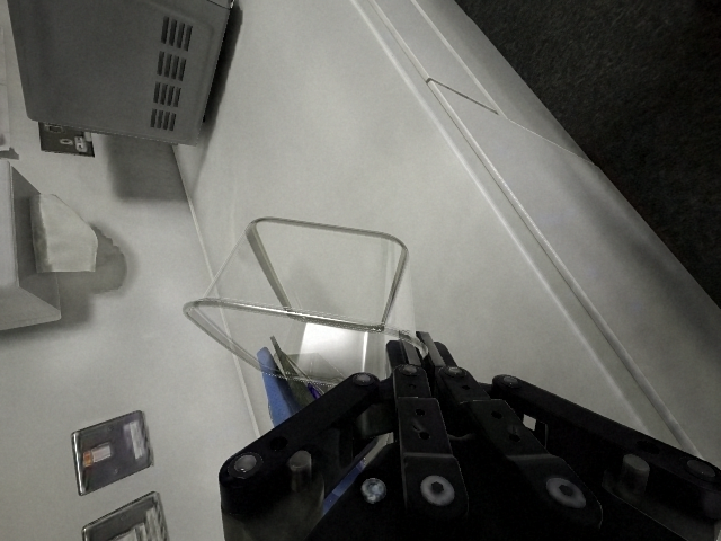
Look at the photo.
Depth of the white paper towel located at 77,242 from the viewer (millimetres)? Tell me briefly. Roughly 526 millimeters.
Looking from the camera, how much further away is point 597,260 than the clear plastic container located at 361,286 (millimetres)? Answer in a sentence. My estimate is 192 millimeters.
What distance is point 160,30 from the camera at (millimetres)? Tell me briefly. Somewhere near 461 millimeters.
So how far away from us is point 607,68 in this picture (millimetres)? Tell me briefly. Around 875 millimeters.
